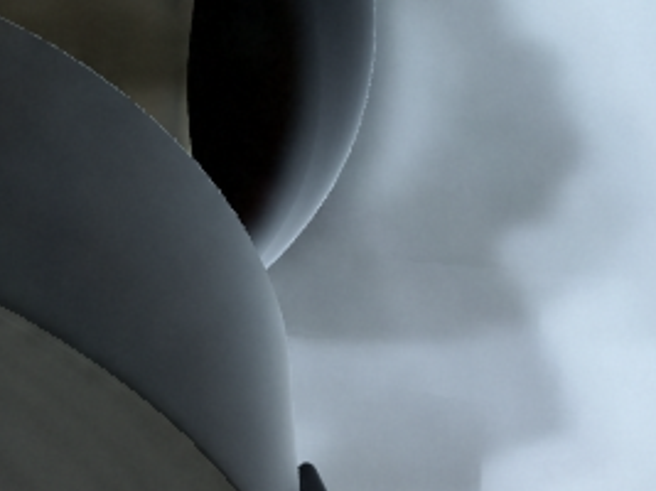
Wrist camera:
The scene depth at the spot at (635, 185) is 28.3 centimeters.
The spot at (170, 163) and the spot at (635, 185) sit about 18.8 centimeters from each other.
From the viewpoint of this photo, the spot at (325, 367) is 31.3 centimeters away.
The camera sees the spot at (62, 33) at a depth of 16.9 centimeters.
Of the two, the spot at (18, 271) and the spot at (170, 163), the one nearest the camera is the spot at (18, 271).
